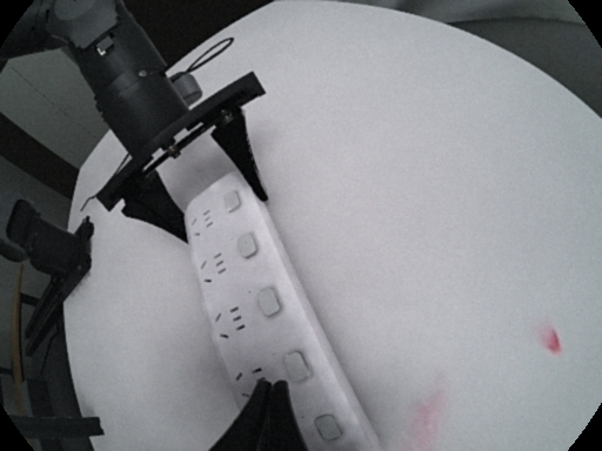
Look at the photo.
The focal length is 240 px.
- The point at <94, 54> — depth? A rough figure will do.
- The photo places the point at <94, 54> at a depth of 9 cm.
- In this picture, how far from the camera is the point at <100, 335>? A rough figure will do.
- The photo places the point at <100, 335> at a depth of 23 cm.
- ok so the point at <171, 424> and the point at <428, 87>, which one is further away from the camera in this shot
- Of the point at <171, 424> and the point at <428, 87>, the one farther from the camera is the point at <428, 87>.
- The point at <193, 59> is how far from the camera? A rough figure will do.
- In camera coordinates, the point at <193, 59> has a depth of 49 cm.
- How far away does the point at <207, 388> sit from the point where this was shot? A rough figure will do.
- The point at <207, 388> is at a depth of 16 cm.
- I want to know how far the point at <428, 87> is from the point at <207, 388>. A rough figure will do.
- The point at <428, 87> and the point at <207, 388> sit about 35 cm from each other.
